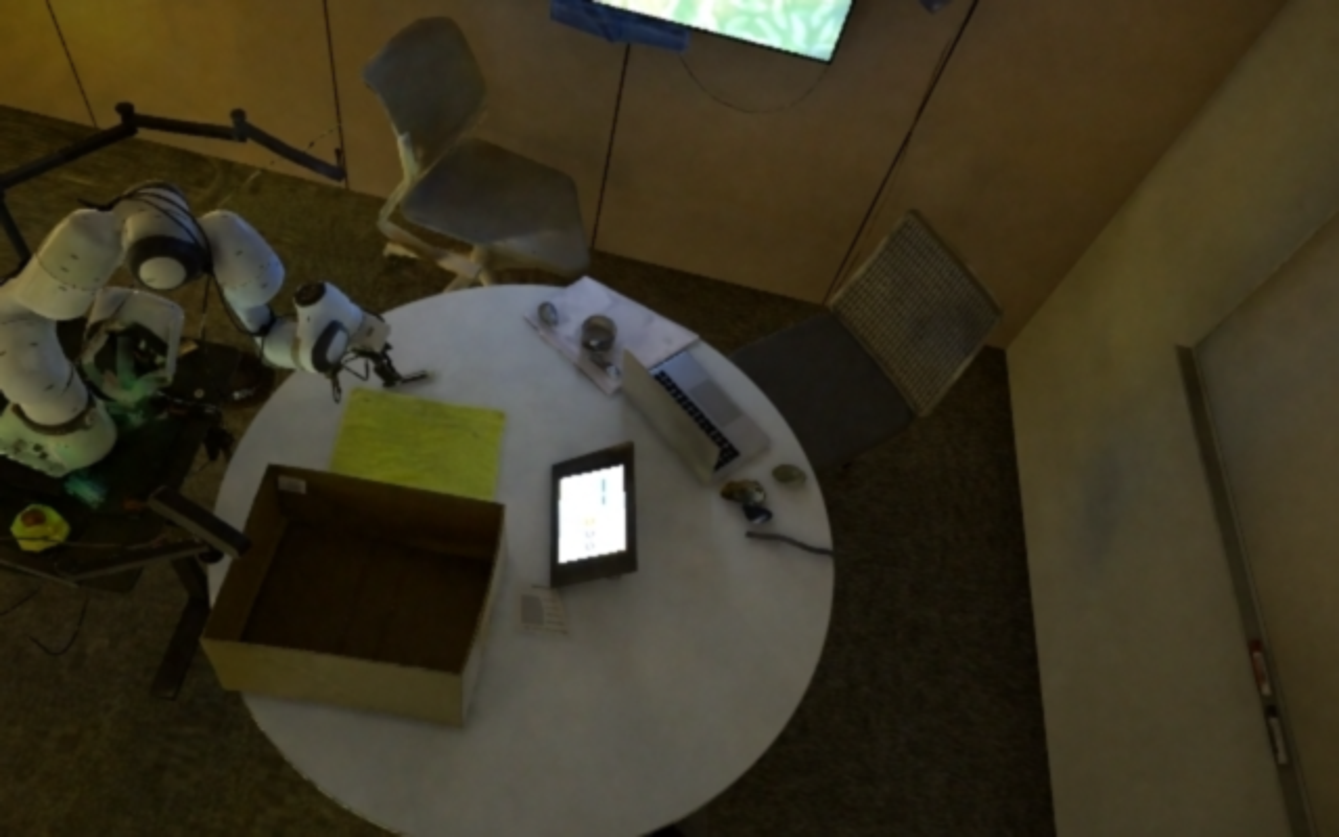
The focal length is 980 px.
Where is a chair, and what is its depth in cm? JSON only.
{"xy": [852, 392], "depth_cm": 289.6}
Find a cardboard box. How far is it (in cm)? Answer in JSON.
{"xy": [335, 543], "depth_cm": 208.2}
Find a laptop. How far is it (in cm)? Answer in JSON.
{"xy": [685, 421], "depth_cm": 221.4}
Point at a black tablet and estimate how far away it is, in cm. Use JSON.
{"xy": [580, 513], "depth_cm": 217.9}
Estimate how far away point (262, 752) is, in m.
2.514
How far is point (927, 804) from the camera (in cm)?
276.1
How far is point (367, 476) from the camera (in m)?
2.180
